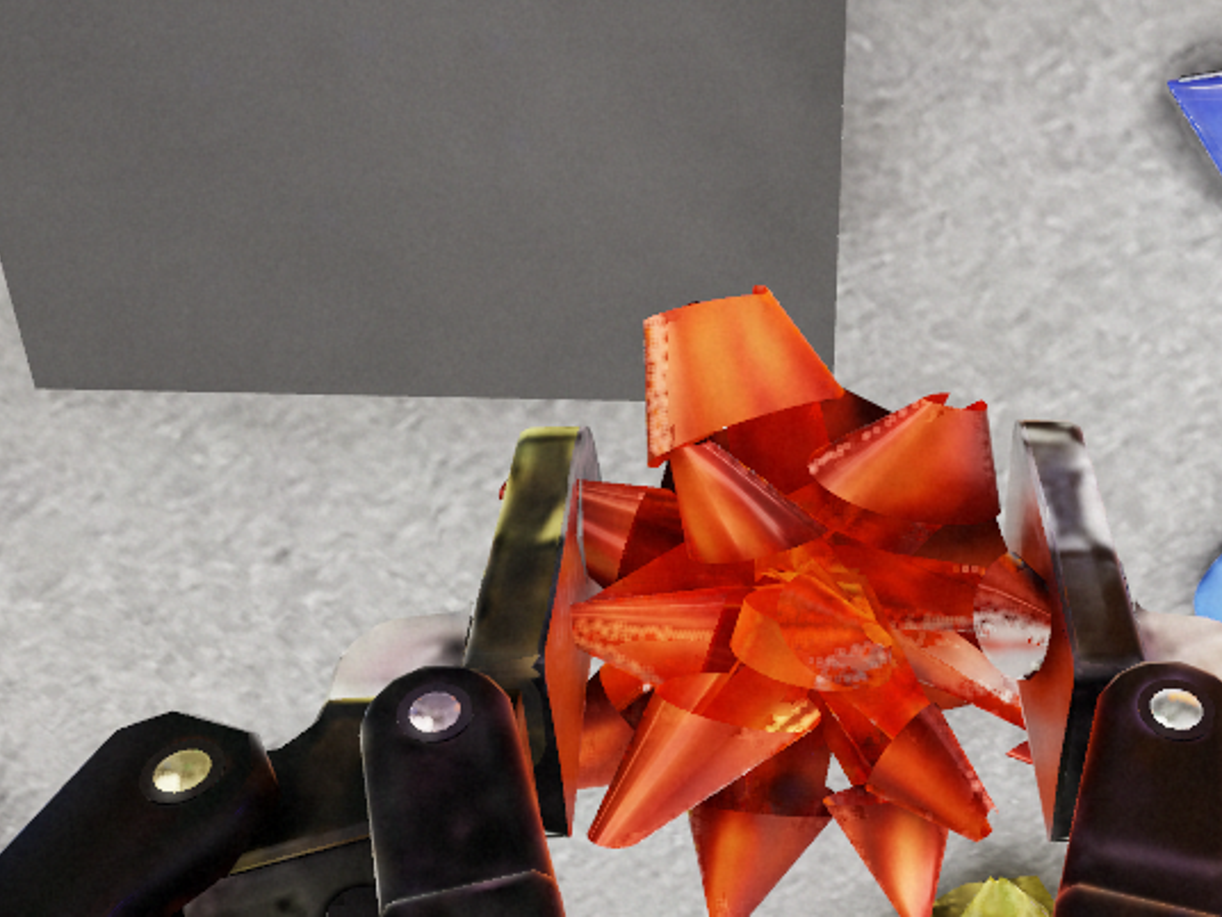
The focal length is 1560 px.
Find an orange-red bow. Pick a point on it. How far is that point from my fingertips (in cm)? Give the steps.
Where the fingertips would meet: at (806, 490), depth: about 16.9 cm
Orange-red bow: at (858, 644), depth: about 13.4 cm
Ahead = object depth - fingertip depth = 13.4 - 16.9 = -3.5 cm
Right of the fingertips: about 0.4 cm
Down from the fingertips: about 1.0 cm
Total distance = sqrt(ahead^2 + right^2 + down^2) = sqrt((-3.5)^2 + 0.4^2 + 1.0^2) = 3.7 cm
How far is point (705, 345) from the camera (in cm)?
14.8
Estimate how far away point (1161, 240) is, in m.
0.302
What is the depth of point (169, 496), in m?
0.333
